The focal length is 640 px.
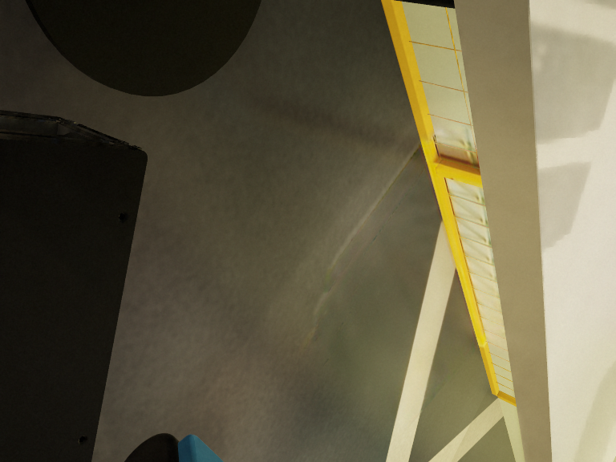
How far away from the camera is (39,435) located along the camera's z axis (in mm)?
560

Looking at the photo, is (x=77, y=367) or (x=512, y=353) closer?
(x=512, y=353)

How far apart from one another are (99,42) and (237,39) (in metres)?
0.262

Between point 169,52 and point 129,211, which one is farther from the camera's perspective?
point 169,52

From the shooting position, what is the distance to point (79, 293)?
21.43 inches

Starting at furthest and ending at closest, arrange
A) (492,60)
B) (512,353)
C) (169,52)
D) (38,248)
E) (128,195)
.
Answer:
(169,52) → (128,195) → (38,248) → (512,353) → (492,60)

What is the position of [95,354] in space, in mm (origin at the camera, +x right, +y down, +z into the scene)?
(-194, 112, 579)

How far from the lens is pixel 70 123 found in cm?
60.2

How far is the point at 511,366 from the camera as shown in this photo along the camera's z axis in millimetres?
290

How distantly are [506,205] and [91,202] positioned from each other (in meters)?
0.407

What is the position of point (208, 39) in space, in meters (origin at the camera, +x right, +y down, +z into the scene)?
(-0.158, -0.305, 1.016)

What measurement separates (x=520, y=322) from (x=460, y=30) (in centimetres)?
13.7

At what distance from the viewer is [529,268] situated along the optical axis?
0.215 meters

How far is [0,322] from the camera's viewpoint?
0.495 m

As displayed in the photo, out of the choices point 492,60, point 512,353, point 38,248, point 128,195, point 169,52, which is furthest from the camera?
point 169,52

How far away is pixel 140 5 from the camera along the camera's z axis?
901 mm

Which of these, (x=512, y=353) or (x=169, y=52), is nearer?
(x=512, y=353)

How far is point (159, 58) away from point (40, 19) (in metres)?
0.193

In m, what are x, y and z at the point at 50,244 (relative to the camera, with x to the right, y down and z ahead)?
(-0.205, 0.011, 0.506)

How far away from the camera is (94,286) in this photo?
1.818 feet

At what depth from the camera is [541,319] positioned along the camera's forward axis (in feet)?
0.781

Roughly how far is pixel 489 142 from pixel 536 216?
0.030 metres
